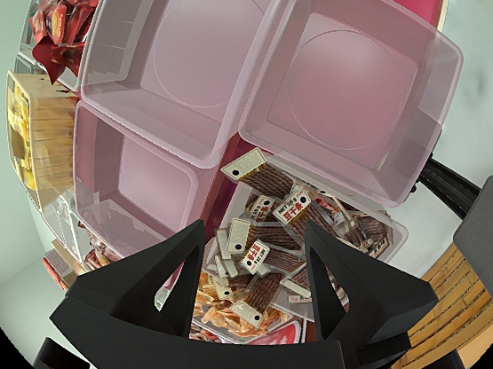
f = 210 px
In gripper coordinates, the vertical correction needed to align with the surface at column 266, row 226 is 152 millimetres down.
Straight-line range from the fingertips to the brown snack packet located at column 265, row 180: 222 millimetres.
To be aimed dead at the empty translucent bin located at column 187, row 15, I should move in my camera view up.
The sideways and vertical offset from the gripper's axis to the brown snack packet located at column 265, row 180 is 13 millimetres right and 81 millimetres down.
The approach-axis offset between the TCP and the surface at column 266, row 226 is 177 millimetres.
